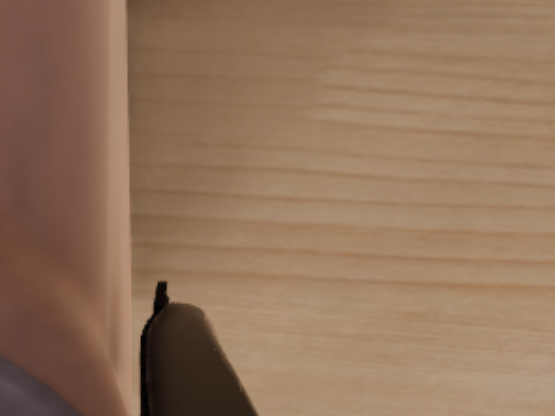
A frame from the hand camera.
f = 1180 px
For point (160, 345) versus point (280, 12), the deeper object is point (280, 12).
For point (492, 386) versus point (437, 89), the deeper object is point (492, 386).
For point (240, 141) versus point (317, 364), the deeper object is point (317, 364).
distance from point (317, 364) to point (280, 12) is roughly 0.126 meters
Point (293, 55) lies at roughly 0.215 meters from the camera.
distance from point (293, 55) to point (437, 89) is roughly 0.029 meters
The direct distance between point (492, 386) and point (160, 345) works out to 0.246 meters.
